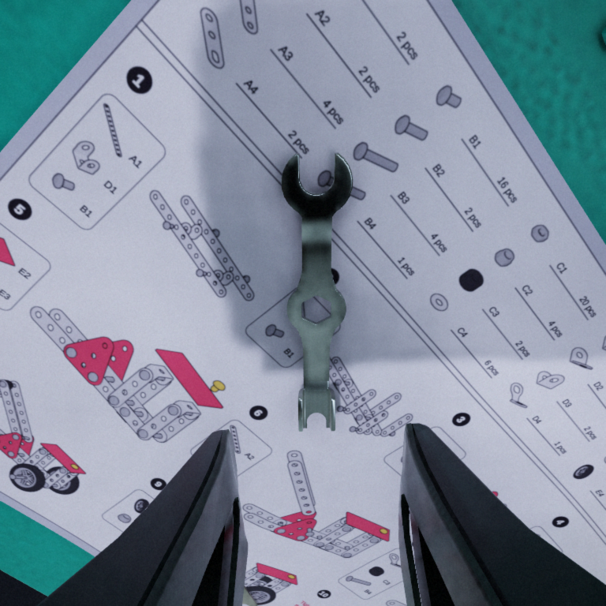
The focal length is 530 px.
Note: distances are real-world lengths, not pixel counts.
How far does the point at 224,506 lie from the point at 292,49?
0.079 m

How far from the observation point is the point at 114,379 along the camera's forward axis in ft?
0.432

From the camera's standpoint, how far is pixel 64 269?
0.383ft

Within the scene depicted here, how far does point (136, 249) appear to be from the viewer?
4.50 inches

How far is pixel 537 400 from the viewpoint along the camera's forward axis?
0.135 m

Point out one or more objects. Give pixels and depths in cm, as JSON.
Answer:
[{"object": "small wrench", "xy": [319, 234], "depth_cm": 11.0}]

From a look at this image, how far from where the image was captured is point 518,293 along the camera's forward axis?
0.394 feet

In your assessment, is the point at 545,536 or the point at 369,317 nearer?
the point at 369,317

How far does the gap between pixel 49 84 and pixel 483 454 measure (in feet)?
0.444

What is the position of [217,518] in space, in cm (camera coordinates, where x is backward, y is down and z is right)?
(-7.8, 3.2, -1.3)

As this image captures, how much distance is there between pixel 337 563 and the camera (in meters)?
0.168

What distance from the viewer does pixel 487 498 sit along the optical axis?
70mm

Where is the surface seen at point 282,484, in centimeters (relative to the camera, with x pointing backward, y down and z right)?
(-14.7, 5.1, -0.6)

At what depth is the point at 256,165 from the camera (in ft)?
0.344

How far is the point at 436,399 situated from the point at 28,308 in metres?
0.101

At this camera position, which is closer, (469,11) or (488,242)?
(469,11)

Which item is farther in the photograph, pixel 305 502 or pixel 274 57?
pixel 305 502

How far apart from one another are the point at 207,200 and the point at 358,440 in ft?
0.245
